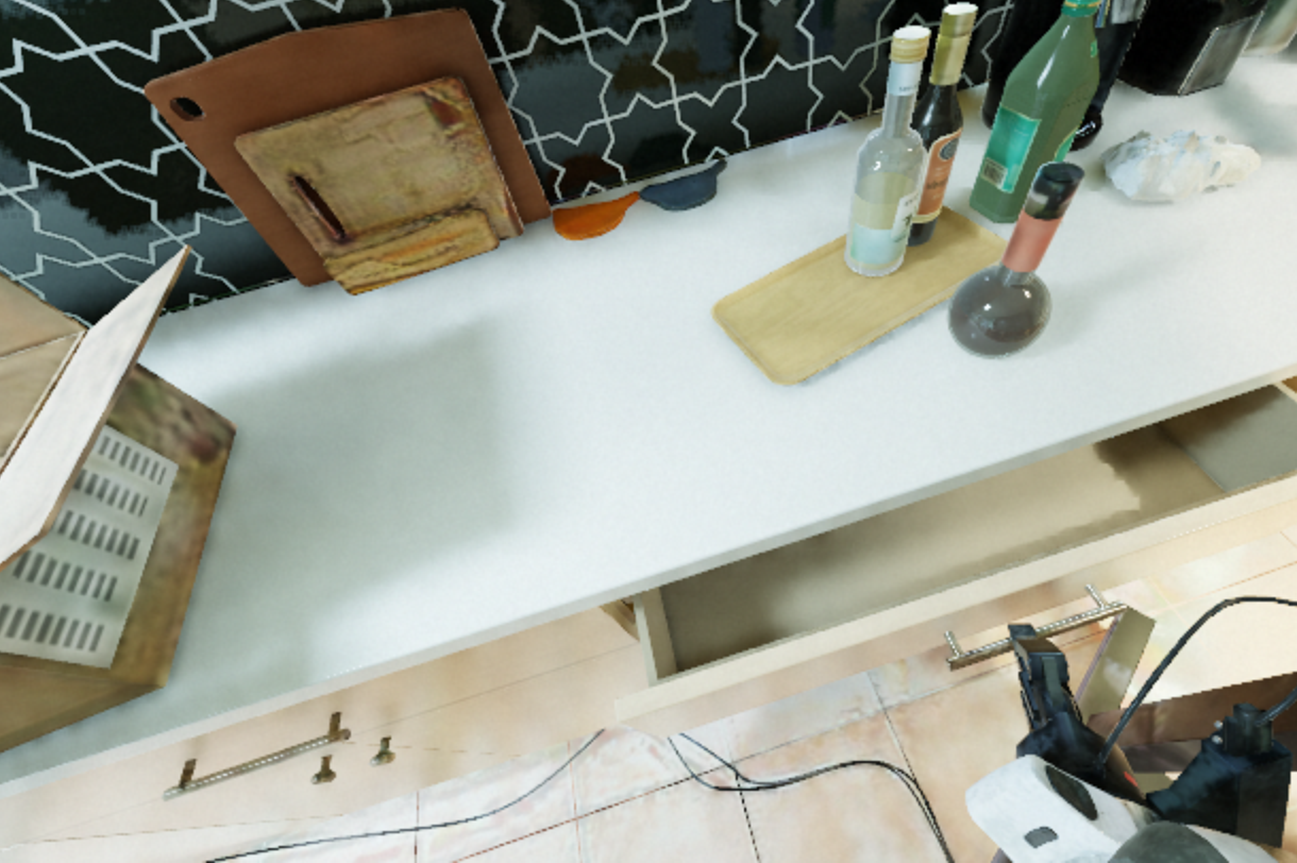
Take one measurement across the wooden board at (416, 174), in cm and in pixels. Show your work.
True span ≈ 29.0 cm
Endpoints: (285, 212), (492, 153)
Span in pixels = √((492 − 285)² + (212 − 153)²) = 215 px
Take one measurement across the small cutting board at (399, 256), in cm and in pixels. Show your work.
True span ≈ 23.9 cm
Endpoints: (333, 279), (492, 226)
Span in pixels = √((492 − 333)² + (279 − 226)²) = 168 px
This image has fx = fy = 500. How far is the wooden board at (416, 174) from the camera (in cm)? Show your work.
Distance = focal length × true span ÷ span in pixels = 500 × 29.0 ÷ 215 = 67.4 cm
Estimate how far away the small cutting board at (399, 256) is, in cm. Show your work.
Distance = focal length × true span ÷ span in pixels = 500 × 23.9 ÷ 168 = 71.1 cm
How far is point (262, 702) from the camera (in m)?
0.433
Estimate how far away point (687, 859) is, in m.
1.039
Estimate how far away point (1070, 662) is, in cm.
114.6
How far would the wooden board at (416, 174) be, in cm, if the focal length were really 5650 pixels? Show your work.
Distance = focal length × true span ÷ span in pixels = 5650 × 29.0 ÷ 215 = 762.1 cm
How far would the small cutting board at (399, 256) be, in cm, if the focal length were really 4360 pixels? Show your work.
Distance = focal length × true span ÷ span in pixels = 4360 × 23.9 ÷ 168 = 620.3 cm
